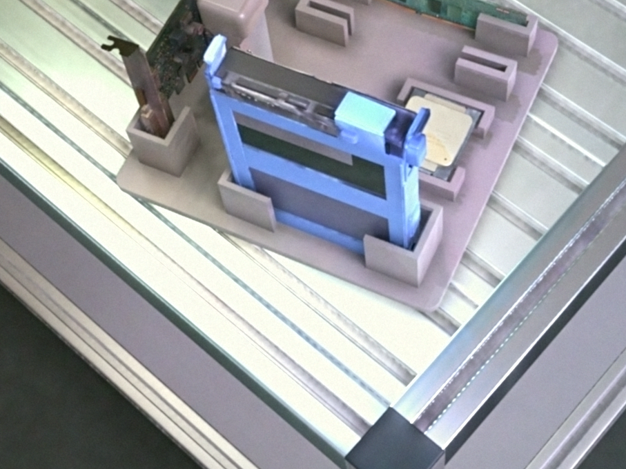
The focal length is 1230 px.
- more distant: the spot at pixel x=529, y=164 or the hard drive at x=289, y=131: The spot at pixel x=529, y=164
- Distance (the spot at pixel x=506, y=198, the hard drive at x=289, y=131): 0.179 metres
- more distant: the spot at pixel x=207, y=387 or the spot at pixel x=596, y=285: The spot at pixel x=207, y=387
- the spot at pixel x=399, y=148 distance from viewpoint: 0.599 metres
